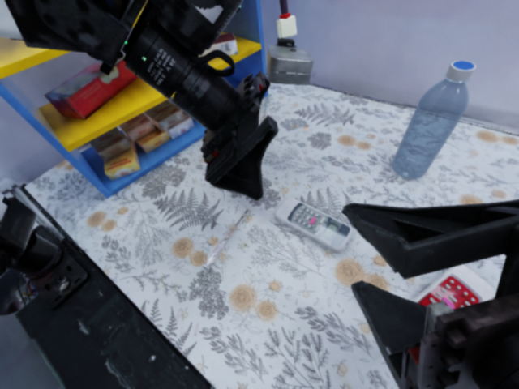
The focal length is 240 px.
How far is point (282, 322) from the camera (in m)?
0.35
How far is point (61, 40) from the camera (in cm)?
19.0
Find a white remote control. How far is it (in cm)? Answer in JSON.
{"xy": [305, 221], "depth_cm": 42.7}
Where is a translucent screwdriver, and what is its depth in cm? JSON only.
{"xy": [217, 251], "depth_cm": 41.7}
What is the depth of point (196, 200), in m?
0.51
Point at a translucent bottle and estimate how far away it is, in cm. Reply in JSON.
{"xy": [430, 133], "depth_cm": 38.8}
